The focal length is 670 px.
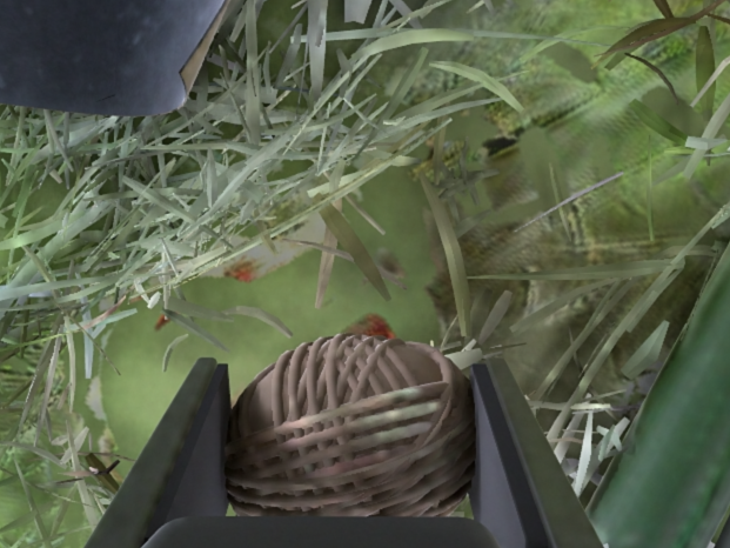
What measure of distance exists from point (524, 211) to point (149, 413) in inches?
5.46

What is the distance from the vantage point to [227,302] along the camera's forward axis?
219mm

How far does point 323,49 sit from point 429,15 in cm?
4.6

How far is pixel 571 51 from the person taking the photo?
224mm

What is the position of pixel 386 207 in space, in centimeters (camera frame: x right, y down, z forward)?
(0.7, -2.2, 22.1)

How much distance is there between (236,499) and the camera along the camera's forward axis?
13.6 cm

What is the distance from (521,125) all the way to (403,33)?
51 millimetres

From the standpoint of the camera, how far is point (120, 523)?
0.09m

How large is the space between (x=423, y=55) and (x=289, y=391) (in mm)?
118

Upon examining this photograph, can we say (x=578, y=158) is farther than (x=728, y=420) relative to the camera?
Yes

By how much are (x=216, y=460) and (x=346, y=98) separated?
4.72 inches

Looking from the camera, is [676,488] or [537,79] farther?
[537,79]

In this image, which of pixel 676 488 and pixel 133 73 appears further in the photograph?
pixel 133 73

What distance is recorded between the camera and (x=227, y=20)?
8.22 inches

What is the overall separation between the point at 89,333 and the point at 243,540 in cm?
19.5

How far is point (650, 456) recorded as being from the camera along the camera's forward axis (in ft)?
0.63

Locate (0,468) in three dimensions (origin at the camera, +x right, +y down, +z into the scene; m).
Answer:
(-0.116, 0.062, 0.213)

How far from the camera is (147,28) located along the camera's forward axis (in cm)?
21.0

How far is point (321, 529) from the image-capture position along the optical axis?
0.140 ft

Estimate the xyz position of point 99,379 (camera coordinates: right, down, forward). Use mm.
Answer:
(-86, 34, 218)

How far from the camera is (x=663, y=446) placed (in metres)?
0.19
